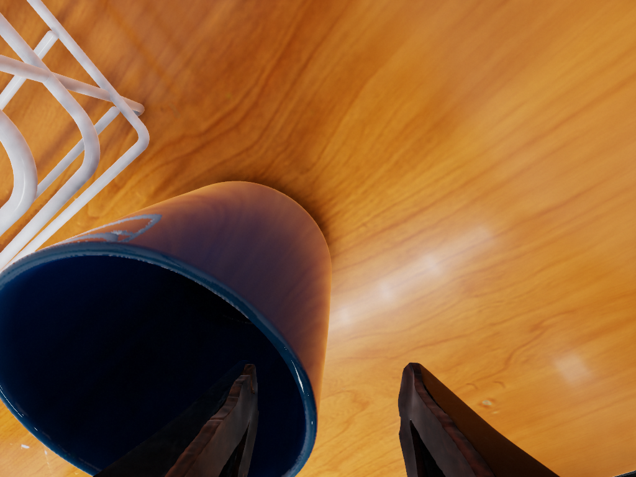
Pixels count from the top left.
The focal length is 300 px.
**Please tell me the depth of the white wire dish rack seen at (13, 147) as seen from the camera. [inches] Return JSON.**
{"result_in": 2.4}

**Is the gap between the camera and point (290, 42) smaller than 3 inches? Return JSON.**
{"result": false}

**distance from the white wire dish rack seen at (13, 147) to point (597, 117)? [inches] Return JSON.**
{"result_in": 7.0}

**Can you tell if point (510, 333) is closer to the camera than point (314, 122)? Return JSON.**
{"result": false}

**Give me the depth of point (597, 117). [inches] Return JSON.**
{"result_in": 4.6}

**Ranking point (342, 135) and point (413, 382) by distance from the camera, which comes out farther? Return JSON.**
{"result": "point (342, 135)"}

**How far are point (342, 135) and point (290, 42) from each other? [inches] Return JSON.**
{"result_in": 1.6}

